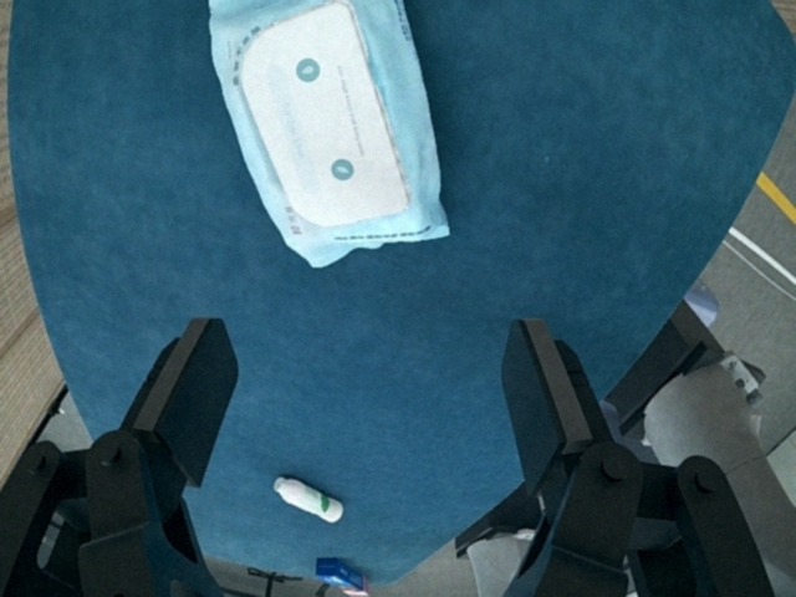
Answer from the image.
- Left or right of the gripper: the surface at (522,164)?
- Right.
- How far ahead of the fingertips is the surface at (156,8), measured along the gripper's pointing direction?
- Approximately 20.9 centimetres.
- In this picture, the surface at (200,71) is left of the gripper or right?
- Left.
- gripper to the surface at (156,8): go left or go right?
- Left.
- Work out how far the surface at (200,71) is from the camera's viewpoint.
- Approximately 23.0 centimetres.
